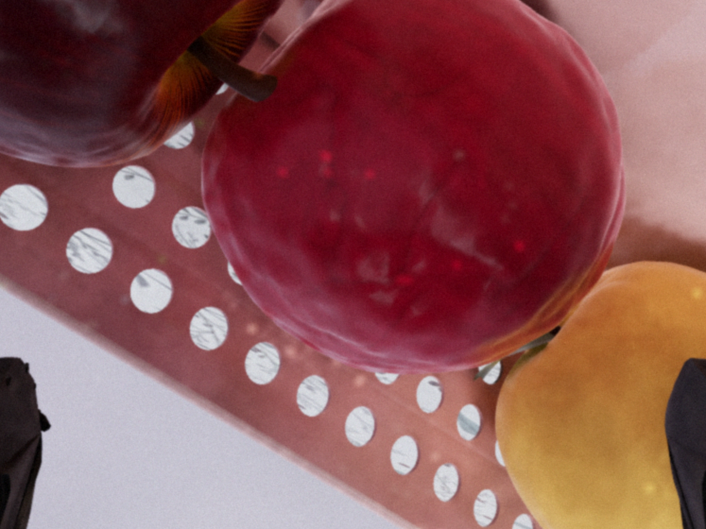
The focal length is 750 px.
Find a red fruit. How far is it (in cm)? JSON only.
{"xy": [440, 120], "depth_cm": 10.0}
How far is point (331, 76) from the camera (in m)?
0.106
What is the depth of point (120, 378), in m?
0.516
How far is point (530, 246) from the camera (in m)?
0.104
